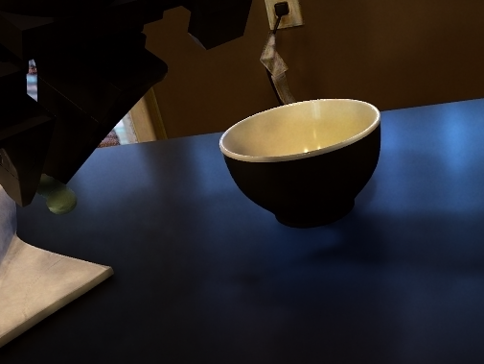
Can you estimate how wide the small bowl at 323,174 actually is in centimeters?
I'd say 9.8 cm.
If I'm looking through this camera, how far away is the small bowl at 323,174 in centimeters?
It's about 34.8 cm away.
